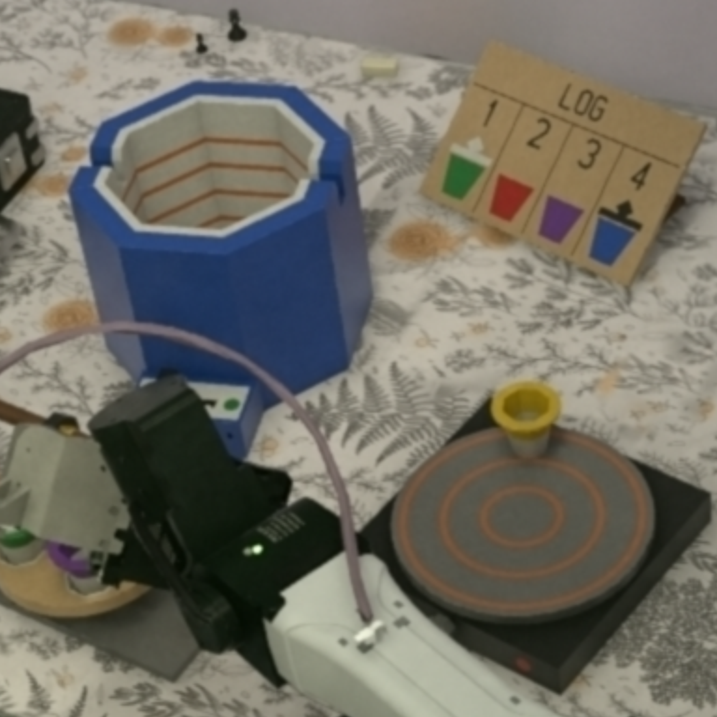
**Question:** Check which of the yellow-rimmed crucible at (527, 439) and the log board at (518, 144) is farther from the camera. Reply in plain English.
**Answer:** It's the log board.

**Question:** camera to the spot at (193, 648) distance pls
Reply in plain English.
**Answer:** I'd estimate 1.55 m.

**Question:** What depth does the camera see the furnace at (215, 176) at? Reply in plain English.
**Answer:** Depth: 1.78 m.

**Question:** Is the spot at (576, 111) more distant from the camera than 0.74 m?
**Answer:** Yes.

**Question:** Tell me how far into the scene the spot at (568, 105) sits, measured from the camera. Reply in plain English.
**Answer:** 1.81 m from the camera.

